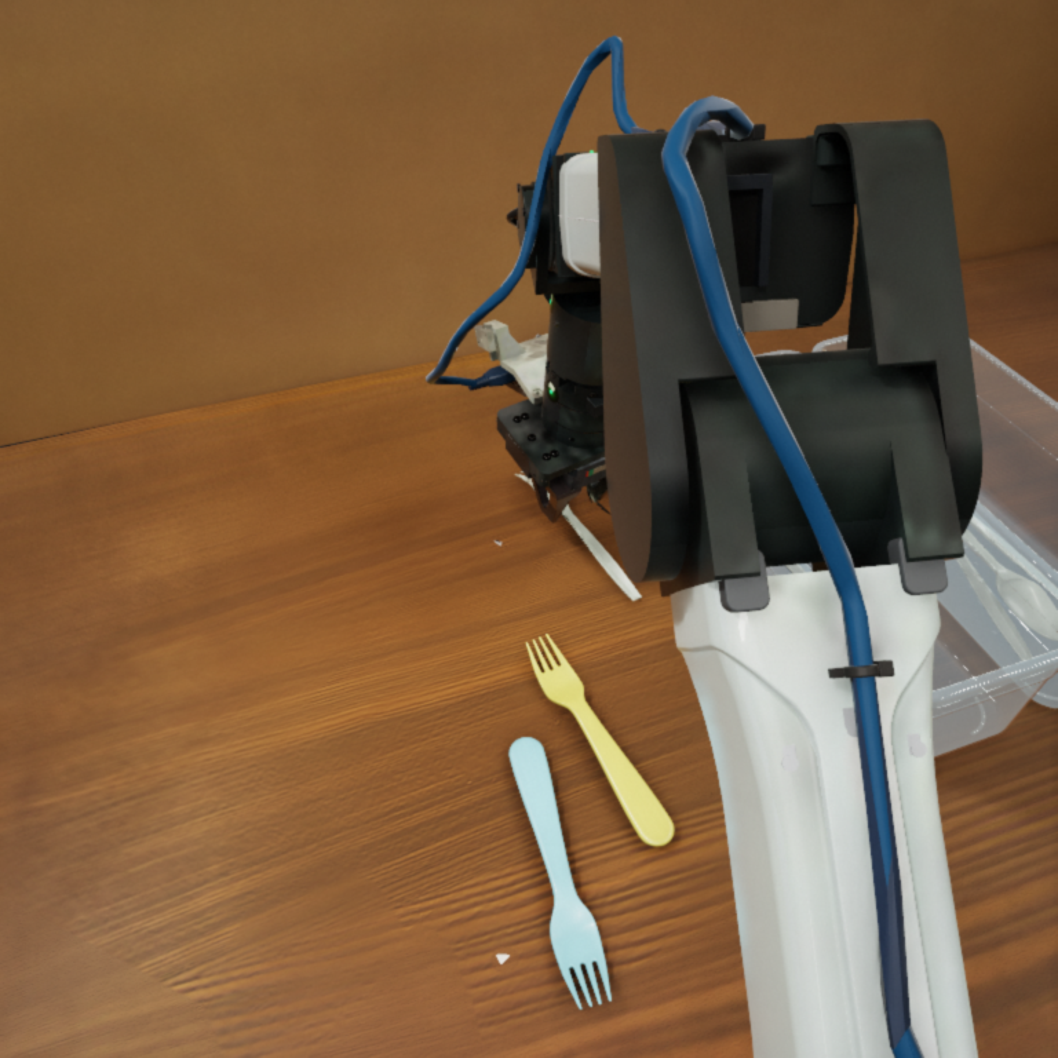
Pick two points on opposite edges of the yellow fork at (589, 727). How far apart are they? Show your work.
True span ≈ 15.6 cm
Edges: (533, 642), (666, 844)
Apparent span = √((666 - 533)² + (844 - 642)²) = 242 px
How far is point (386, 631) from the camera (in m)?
0.60
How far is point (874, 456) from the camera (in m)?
0.23
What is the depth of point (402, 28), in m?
0.64
